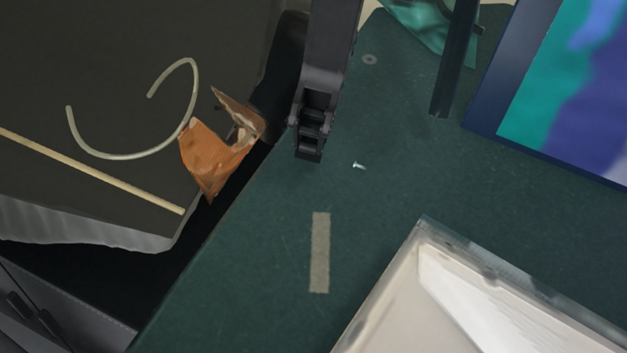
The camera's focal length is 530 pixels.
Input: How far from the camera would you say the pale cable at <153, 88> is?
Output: Estimated at 19.6 inches.
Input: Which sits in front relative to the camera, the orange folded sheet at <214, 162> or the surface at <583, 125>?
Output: Closer: the surface at <583, 125>
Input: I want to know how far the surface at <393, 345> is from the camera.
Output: That's 9.7 inches.
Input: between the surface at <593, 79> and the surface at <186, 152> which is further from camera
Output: the surface at <186, 152>
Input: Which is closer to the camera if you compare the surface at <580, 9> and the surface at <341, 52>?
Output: That would be the surface at <341, 52>.
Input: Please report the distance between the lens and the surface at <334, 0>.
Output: The camera is 9.9 inches from the surface at <334, 0>.
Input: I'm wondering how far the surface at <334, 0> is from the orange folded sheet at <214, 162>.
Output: Best guess: 9.4 inches.
